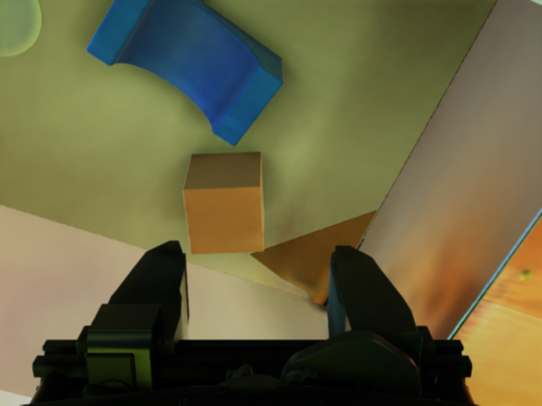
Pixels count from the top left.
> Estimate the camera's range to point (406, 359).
It's 127 mm away.
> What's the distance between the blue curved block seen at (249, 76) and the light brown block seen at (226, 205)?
That's roughly 49 mm.
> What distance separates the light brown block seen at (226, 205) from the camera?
Roughly 227 mm.
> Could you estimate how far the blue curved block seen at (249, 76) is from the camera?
207 mm.
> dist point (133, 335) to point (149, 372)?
It's about 9 mm.
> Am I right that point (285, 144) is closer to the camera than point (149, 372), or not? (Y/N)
N.
